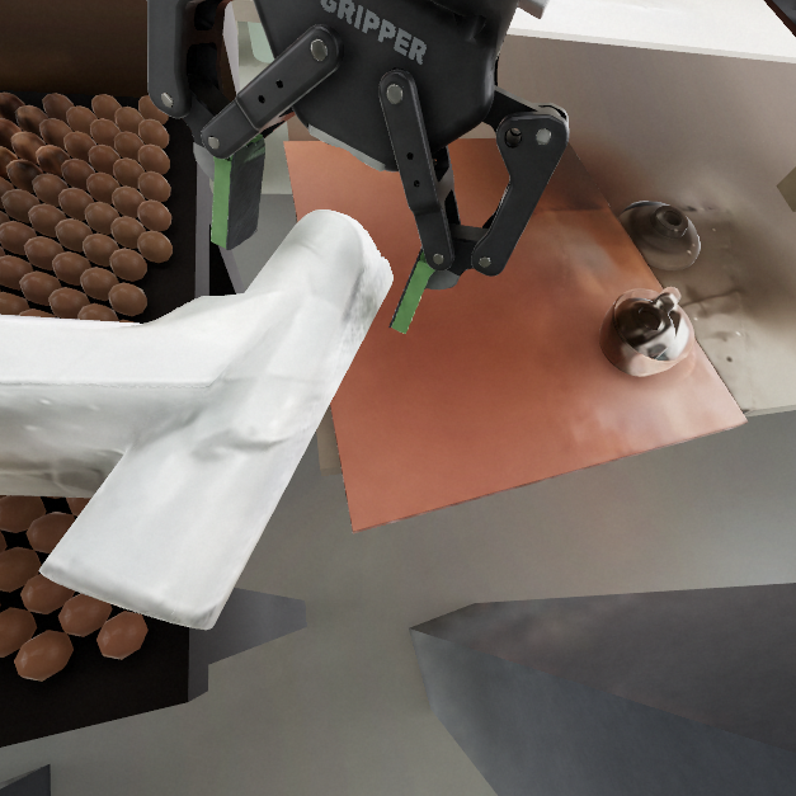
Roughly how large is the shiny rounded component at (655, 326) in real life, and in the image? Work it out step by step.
Physical size ≈ 12.4 cm
Edges: (600, 345), (687, 316)
Size in the image = √((687 − 600)² + (345 − 316)²) = 92 px
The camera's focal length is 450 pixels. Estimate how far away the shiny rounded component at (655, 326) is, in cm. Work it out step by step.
Depth = focal length × physical size ÷ size in the image = 450 × 12.4 ÷ 92 = 60.7 cm
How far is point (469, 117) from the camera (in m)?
0.150
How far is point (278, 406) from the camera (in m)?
0.169
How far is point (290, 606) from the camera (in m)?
0.621
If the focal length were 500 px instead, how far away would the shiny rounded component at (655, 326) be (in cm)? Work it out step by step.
Depth = focal length × physical size ÷ size in the image = 500 × 12.4 ÷ 92 = 67.4 cm
